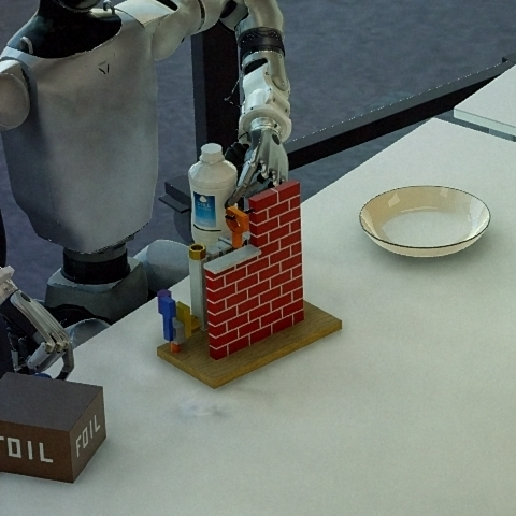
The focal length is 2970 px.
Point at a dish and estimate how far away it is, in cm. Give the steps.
Pixel: (436, 233)
Opposite edges: (359, 220), (489, 220)
Apparent span = 489 - 359 = 130 px
True span ≈ 18.2 cm
Depth = focal length · true span / apparent span = 2970 · 18.2 / 130 = 415.8 cm
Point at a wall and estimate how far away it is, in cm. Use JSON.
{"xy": [268, 270], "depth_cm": 383.1}
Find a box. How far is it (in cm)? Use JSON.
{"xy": [66, 434], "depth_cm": 356.6}
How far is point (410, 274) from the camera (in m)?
4.046
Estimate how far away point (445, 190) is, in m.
4.194
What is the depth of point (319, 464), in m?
3.633
